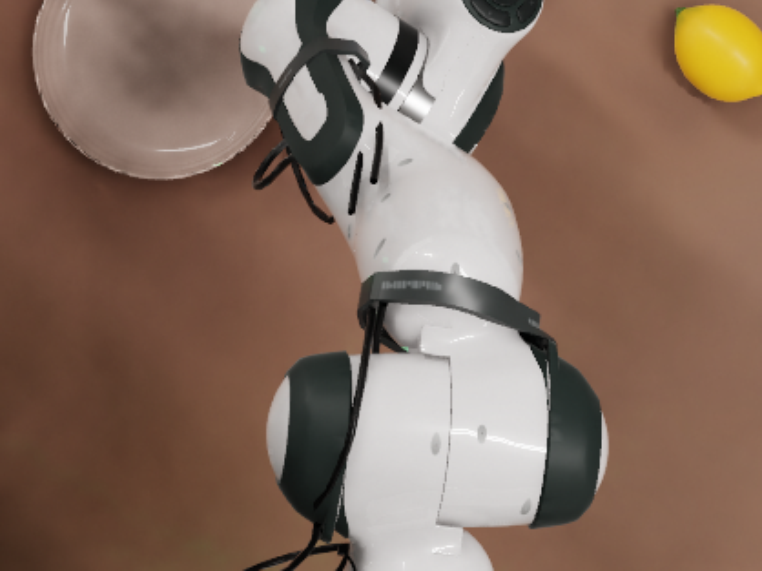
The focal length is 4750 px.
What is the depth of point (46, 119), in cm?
369.9
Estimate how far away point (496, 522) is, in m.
3.05
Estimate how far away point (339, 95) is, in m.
3.21
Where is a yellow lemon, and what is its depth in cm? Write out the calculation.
Pixel: (710, 62)
Edge pixels: (723, 5), (723, 99)
Span in the image = 99 − 5 = 94 px
True span ≈ 7.2 cm
Distance from the camera = focal length × true span / span in the image = 4750 × 7.2 / 94 = 363.8 cm
